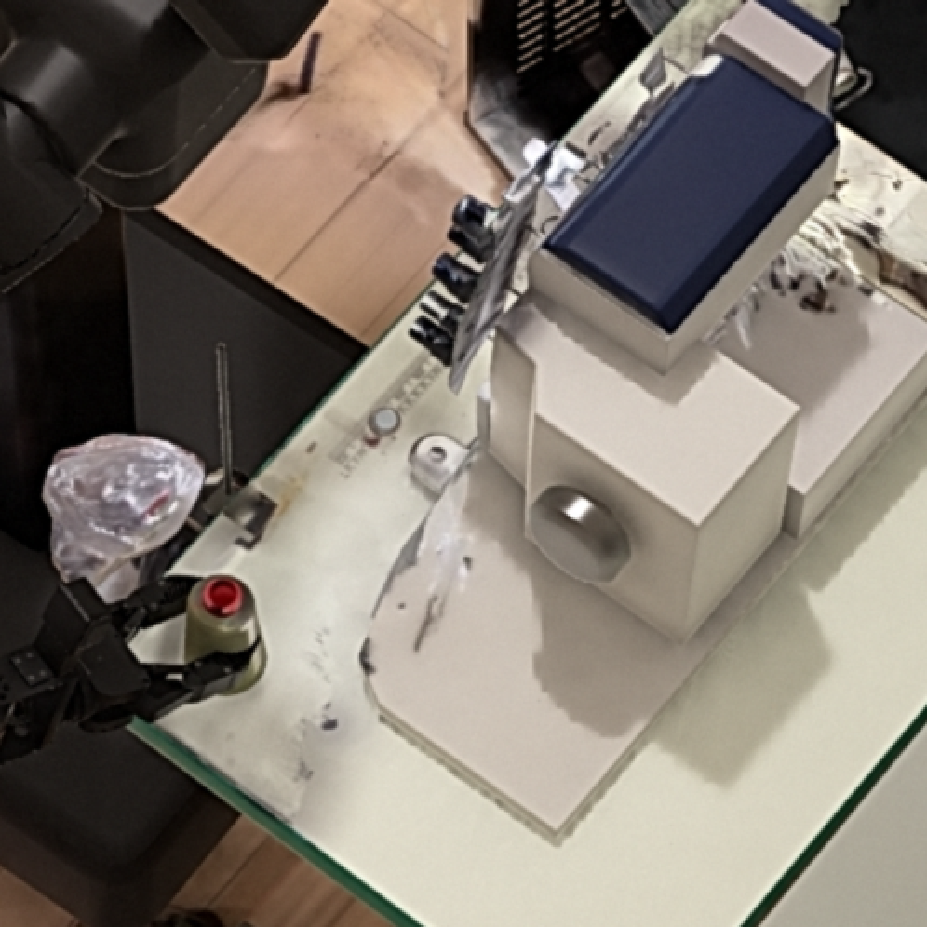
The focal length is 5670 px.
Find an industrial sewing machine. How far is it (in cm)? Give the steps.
Position in the image: (697, 350)
Edges: (374, 699), (854, 133)
Size in the image = √((854 − 374)² + (699 − 133)²) = 742 px
Physical size ≈ 62.2 cm
Distance = focal length × physical size ÷ size in the image = 5670 × 62.2 ÷ 742 = 475.3 cm
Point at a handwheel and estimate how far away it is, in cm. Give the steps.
Position in the image: (589, 538)
Edges: (537, 499), (621, 569)
Size in the image = √((621 − 537)² + (569 − 499)²) = 109 px
Physical size ≈ 8.6 cm
Distance = focal length × physical size ÷ size in the image = 5670 × 8.6 ÷ 109 = 447.4 cm
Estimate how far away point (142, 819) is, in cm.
499.6
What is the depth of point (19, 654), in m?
4.38
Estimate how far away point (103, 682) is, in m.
4.42
